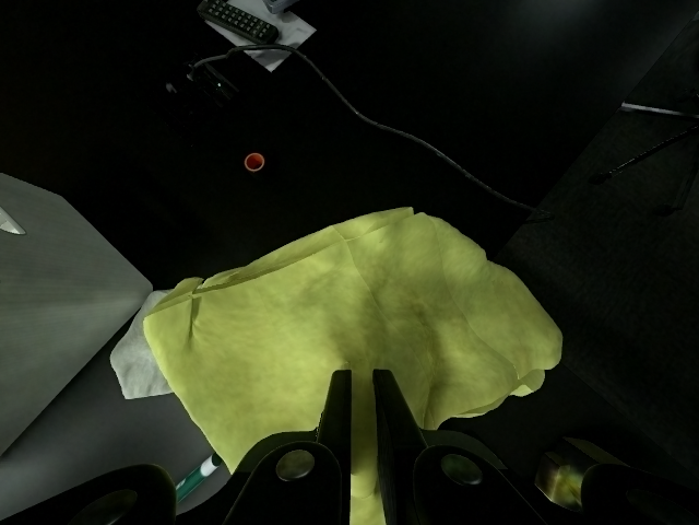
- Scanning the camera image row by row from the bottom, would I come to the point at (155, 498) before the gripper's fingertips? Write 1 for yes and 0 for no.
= 1
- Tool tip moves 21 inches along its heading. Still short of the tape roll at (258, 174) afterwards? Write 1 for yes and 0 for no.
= 0
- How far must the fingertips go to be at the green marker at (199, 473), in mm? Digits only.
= 389
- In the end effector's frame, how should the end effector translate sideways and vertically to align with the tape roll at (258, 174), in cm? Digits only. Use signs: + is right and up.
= -16.0, 23.5
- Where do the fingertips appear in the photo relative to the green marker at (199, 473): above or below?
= above
